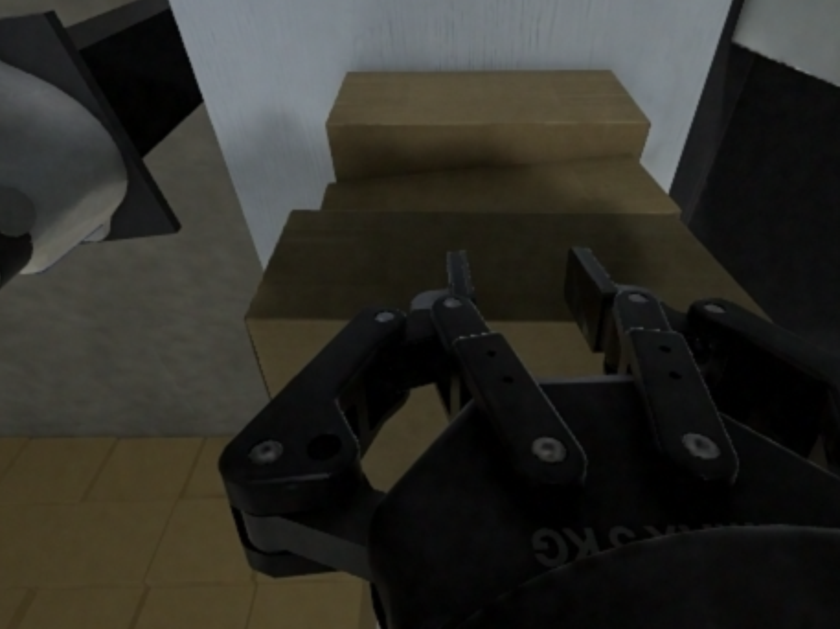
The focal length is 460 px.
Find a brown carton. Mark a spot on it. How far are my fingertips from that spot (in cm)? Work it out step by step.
Where the fingertips would meet: pixel (516, 272), depth ≈ 17.4 cm
Brown carton: pixel (453, 113), depth ≈ 32.0 cm
Ahead = object depth − fingertip depth = 32.0 − 17.4 = 14.6 cm
Right of the fingertips ≈ -2.1 cm
Down from the fingertips ≈ -11.0 cm
Straight-line distance = √(ahead² + right² + down²) = √(14.6² + (-2.1)² + (-11.0)²) = 18.4 cm
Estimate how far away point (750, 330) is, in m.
0.11
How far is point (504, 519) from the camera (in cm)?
7.1
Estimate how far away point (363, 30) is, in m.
0.37
